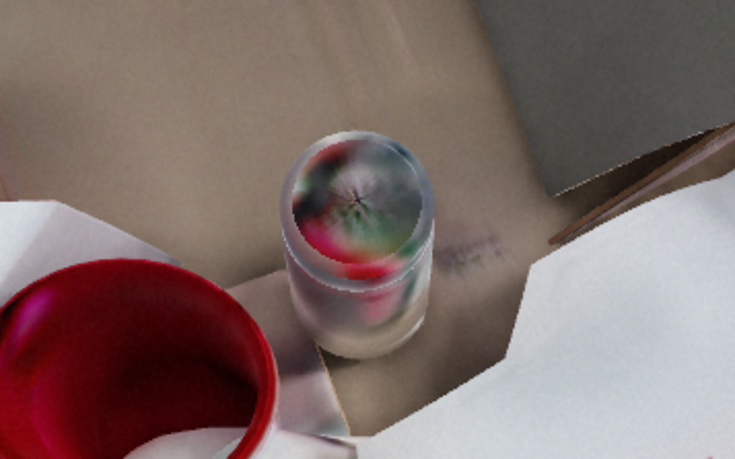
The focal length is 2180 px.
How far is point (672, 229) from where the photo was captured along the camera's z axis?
905mm

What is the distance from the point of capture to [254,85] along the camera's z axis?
0.982 m

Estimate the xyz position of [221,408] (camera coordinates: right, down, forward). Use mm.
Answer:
(-60, 74, 906)

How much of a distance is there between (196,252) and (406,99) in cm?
11.7

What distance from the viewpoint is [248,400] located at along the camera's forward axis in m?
0.907

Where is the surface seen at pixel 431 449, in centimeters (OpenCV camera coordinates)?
(2.5, 8.8, 86.9)

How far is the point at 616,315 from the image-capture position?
0.890 metres

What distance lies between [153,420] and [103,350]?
3.6 cm

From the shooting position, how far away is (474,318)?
94.5cm

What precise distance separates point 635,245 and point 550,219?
65 mm

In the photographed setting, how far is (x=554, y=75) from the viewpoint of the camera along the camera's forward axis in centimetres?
94.5

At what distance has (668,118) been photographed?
2.914 ft

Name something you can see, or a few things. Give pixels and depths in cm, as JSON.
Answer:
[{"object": "cylindrical container", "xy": [371, 235], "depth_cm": 81.2}, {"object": "red cup", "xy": [77, 361], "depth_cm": 89.0}]

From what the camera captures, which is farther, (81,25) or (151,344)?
(81,25)

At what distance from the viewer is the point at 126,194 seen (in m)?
0.966

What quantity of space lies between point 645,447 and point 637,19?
17.7 cm

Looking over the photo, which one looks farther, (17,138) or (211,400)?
(17,138)

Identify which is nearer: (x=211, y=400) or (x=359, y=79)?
(x=211, y=400)
